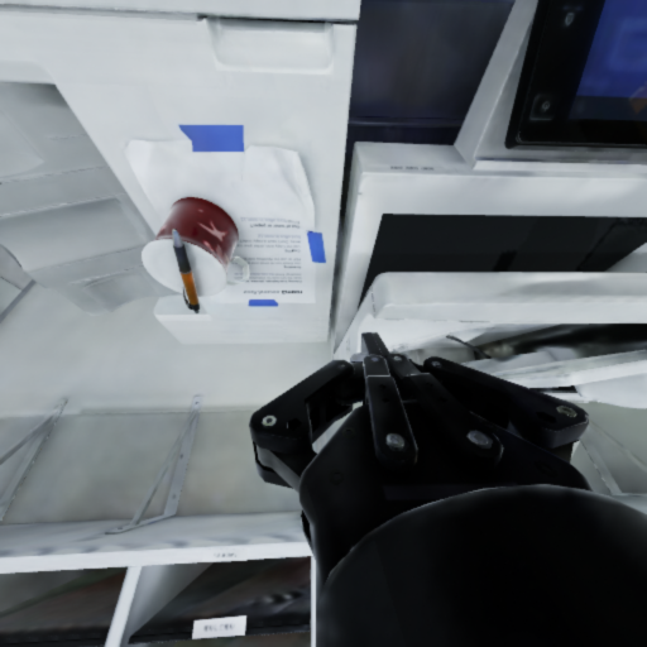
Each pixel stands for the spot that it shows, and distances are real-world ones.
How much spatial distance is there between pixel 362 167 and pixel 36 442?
3.541 feet

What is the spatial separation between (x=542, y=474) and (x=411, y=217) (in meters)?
0.32

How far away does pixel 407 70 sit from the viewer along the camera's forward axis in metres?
0.32

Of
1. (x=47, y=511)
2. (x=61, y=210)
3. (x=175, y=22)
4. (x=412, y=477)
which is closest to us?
(x=412, y=477)

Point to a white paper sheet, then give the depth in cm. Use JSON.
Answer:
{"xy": [217, 158], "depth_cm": 26.1}

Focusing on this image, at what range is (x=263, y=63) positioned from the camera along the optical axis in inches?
8.07

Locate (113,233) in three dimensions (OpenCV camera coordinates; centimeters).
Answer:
(-37.0, -15.9, 40.3)

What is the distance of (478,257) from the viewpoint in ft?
1.24

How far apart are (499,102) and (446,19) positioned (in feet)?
0.53

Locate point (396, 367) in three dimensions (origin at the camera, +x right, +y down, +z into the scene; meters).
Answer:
(0.037, 0.022, 0.116)

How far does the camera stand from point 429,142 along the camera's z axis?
374 millimetres

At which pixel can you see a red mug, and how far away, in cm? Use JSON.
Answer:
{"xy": [200, 219], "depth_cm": 27.6}

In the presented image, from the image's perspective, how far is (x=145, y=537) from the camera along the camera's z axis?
37.9 cm

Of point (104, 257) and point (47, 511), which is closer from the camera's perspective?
point (104, 257)

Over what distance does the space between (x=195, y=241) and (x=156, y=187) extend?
10.7 cm

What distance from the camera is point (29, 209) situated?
0.33 meters

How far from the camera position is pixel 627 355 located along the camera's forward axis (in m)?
0.25

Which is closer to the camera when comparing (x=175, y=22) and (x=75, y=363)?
(x=175, y=22)

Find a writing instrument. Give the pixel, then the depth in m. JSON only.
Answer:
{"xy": [181, 253], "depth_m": 0.241}

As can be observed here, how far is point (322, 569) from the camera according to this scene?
1.89 inches
